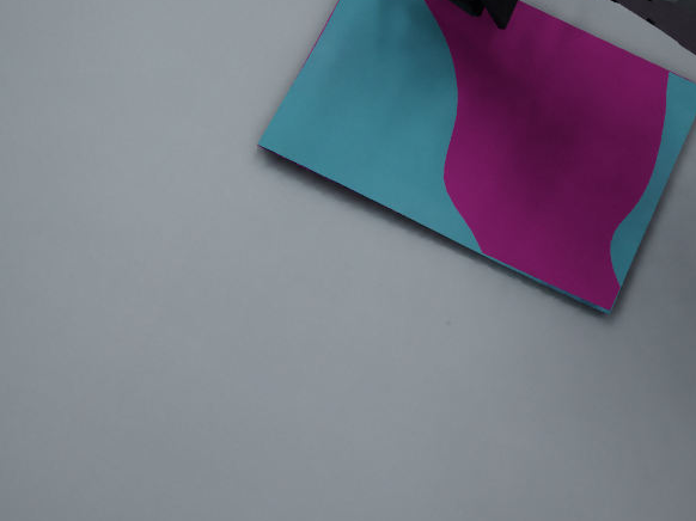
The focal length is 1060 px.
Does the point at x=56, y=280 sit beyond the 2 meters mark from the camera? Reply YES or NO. NO
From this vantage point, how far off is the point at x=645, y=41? 0.890 meters
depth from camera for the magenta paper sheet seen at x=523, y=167 0.850 meters
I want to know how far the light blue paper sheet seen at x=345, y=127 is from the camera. 0.846 meters
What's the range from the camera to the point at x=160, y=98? 0.856 meters
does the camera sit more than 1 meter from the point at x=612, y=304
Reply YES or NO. NO
